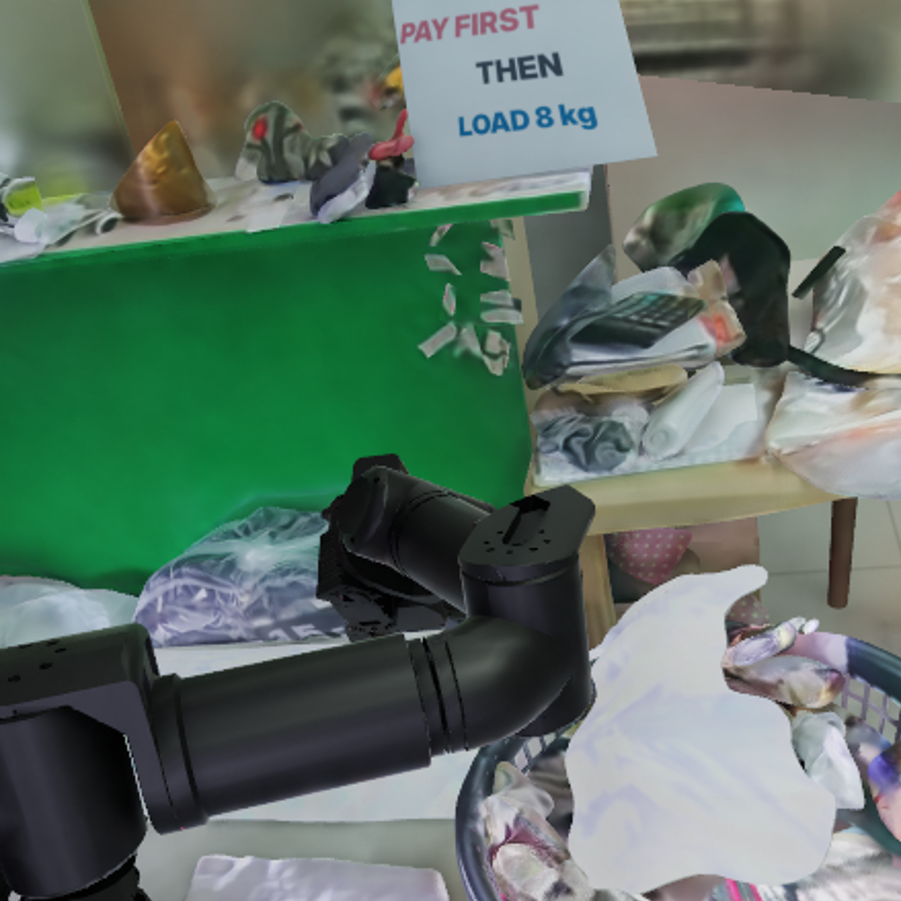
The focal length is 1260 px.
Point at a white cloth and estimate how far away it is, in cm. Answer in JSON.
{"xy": [653, 772], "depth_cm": 100.2}
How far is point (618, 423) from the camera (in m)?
1.60
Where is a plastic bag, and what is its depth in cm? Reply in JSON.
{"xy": [869, 429], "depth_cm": 147.1}
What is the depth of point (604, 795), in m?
1.02
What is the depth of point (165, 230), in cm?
148.6
